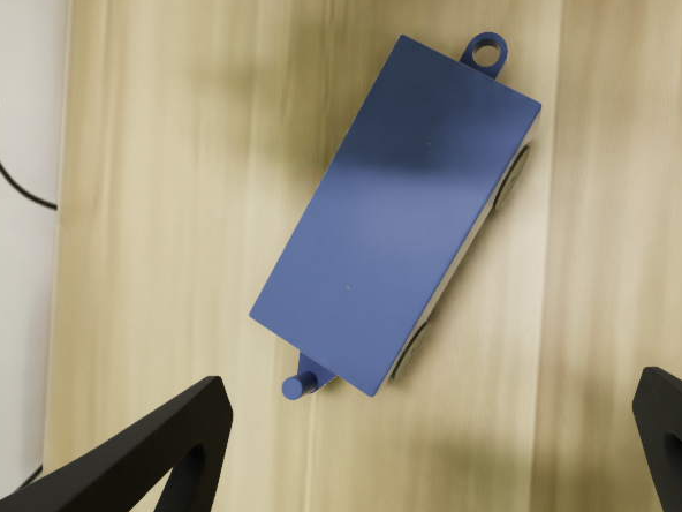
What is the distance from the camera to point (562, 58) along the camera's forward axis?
22.4 cm

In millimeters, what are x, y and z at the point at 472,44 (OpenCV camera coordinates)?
(64, -96, 208)

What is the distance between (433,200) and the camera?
199 millimetres

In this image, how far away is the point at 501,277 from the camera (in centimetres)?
22.8

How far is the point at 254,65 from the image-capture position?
292 mm

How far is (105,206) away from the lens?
0.326m

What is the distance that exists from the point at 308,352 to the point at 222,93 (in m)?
0.169

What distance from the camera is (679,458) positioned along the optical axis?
8.2 centimetres

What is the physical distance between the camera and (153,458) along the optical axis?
8.7 centimetres

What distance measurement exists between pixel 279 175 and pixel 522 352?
169 millimetres

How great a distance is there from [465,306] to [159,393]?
19.4 centimetres

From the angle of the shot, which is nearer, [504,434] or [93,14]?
[504,434]

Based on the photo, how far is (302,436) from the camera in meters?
0.265

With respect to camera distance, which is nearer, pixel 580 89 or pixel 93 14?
pixel 580 89

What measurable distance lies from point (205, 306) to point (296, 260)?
96mm

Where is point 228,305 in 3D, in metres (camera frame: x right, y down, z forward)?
(-0.060, 0.031, 0.288)
